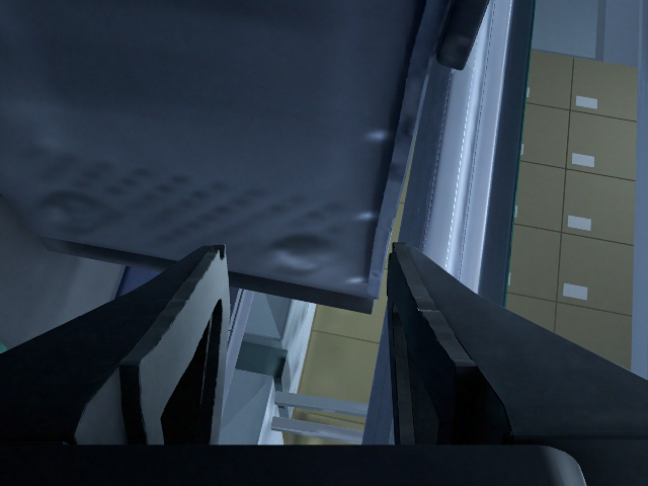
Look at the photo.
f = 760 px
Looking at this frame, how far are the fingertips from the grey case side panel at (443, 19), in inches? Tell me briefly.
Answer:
About 2.6 in.
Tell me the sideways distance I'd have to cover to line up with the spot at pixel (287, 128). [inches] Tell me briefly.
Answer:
Close to 0.3 in to the left.
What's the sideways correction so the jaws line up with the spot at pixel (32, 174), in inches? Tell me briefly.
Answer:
That's 4.3 in to the left.
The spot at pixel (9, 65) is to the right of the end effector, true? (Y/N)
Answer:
N
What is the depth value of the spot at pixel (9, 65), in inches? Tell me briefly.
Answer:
9.0 in.
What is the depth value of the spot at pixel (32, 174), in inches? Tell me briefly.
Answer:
The spot at pixel (32, 174) sits about 11.5 in away.
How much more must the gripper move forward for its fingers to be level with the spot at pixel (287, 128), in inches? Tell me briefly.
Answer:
3.4 in in the pointing direction.
